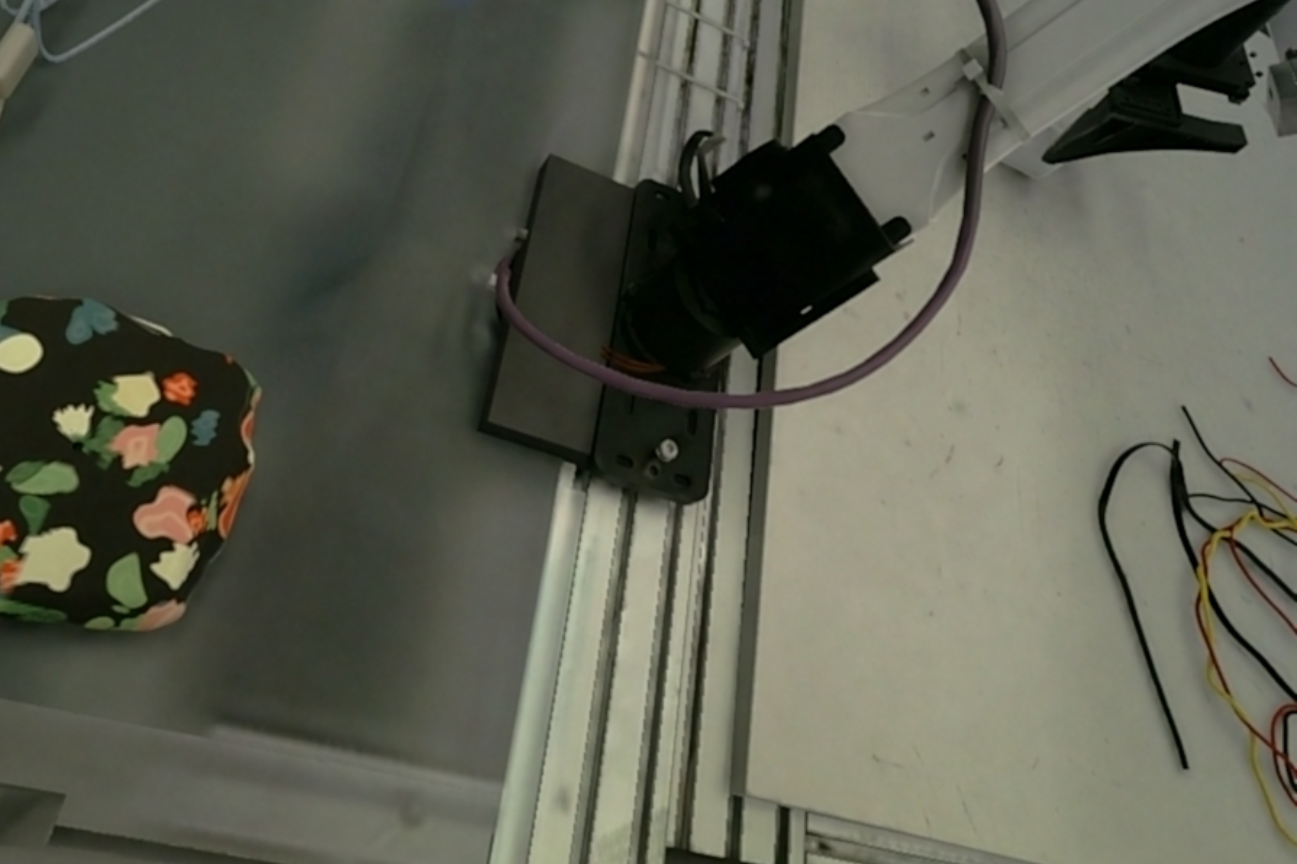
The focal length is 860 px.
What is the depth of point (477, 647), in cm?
41.4
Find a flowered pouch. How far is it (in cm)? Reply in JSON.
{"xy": [38, 455], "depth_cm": 32.8}
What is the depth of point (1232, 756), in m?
0.579
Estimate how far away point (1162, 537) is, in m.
0.640
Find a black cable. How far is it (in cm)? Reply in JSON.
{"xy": [1180, 484], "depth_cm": 65.9}
